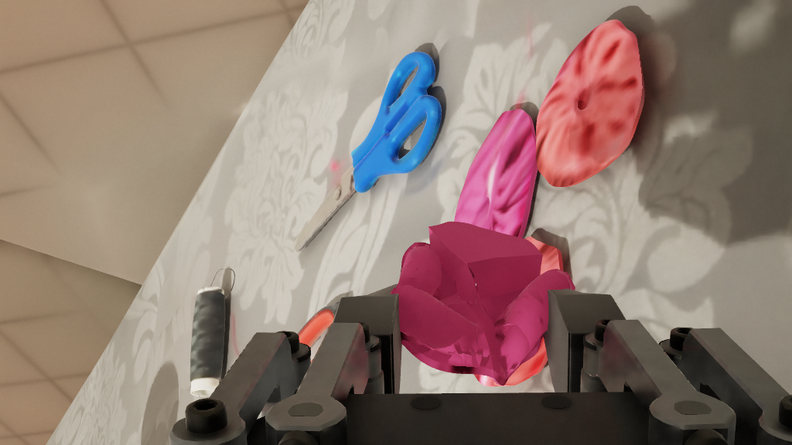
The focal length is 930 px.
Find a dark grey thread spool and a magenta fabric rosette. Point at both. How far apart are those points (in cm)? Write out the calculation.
Dark grey thread spool: at (213, 297), depth: about 53.8 cm
Magenta fabric rosette: at (497, 308), depth: about 22.3 cm
Offset across the image: about 13.3 cm
Depth offset = 53.8 - 22.3 = 31.5 cm
Total distance = sqrt(offset across the image^2 + depth offset^2) = sqrt(13.3^2 + 31.5^2) = 34.2 cm
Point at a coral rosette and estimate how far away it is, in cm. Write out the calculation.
Pixel: (580, 104)
Edge pixels: (552, 186), (633, 33)
Apparent span = sqrt((633 - 552)^2 + (186 - 33)^2) = 173 px
Real span: about 5.2 cm
Depth = focal length * real span / apparent span = 930 * 5.2 / 173 = 28.0 cm
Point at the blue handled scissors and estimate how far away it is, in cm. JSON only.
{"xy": [398, 118], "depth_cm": 39.1}
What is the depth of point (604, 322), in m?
0.170
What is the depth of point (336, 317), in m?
0.189
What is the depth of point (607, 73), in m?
0.272
